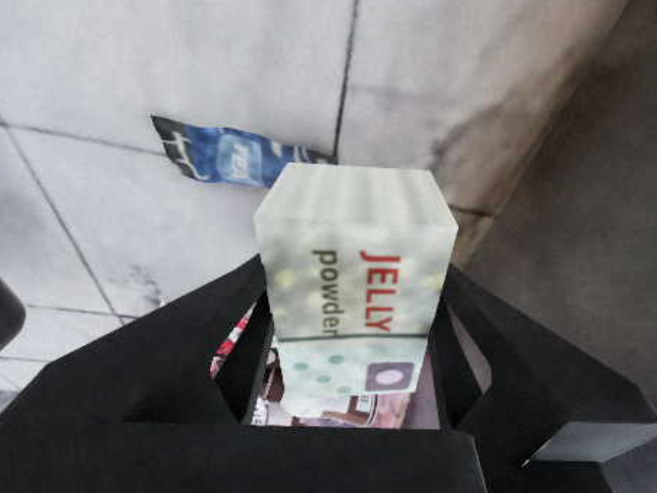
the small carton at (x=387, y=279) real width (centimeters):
6
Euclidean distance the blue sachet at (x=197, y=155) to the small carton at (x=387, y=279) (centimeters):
16
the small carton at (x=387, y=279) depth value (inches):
4
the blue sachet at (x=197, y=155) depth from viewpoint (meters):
0.18
